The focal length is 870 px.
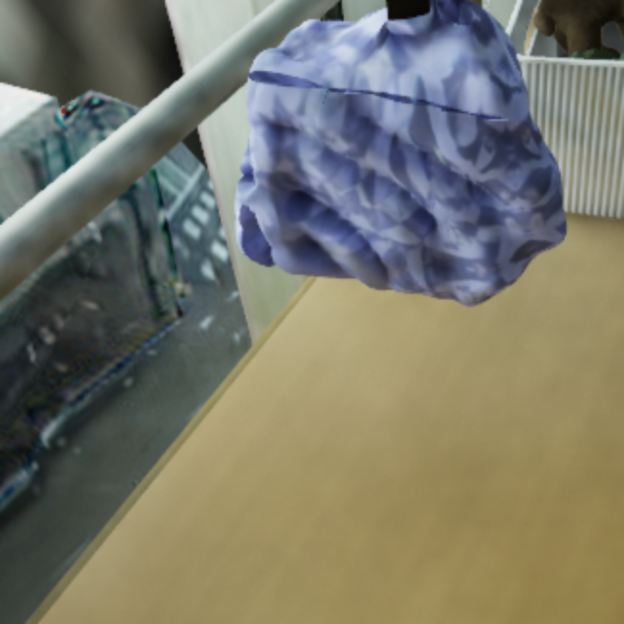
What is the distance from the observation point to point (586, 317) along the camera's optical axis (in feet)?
2.26

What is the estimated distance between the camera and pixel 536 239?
45.2cm

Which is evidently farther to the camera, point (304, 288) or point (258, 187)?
point (304, 288)

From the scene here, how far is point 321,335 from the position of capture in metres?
0.71

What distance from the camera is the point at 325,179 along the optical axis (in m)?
0.47

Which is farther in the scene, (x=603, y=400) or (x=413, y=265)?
(x=603, y=400)

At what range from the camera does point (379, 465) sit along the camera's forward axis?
0.62 metres

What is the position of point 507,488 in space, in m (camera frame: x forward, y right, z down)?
(0.595, 0.127, 0.113)

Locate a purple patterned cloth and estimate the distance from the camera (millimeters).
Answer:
(360,135), 448 millimeters

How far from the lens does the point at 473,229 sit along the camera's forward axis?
1.492 ft

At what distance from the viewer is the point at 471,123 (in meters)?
0.43

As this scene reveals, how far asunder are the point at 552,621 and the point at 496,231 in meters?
0.23

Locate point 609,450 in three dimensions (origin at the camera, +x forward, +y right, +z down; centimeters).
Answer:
(60.5, 19.7, 8.9)

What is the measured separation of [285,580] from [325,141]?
0.28 metres

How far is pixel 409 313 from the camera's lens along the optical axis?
0.71 meters

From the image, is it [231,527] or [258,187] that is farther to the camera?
[231,527]

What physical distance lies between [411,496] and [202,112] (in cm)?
32.3

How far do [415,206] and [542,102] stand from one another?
28.9 cm
